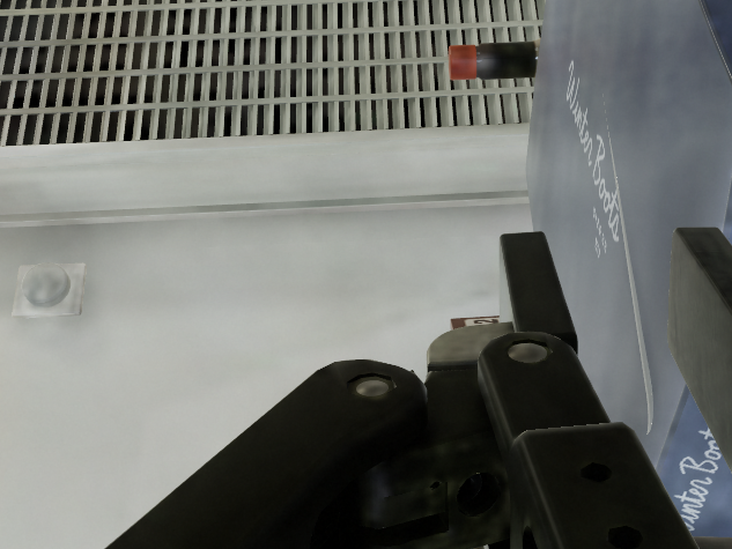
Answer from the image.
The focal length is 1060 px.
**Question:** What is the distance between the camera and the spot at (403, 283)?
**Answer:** 166.3 cm.

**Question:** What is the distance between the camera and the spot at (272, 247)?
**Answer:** 170.1 cm.

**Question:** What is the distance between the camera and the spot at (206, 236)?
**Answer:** 171.5 cm.

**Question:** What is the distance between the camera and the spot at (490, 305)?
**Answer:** 164.0 cm.

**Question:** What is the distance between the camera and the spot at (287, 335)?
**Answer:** 162.9 cm.

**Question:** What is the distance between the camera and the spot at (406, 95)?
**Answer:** 161.6 cm.

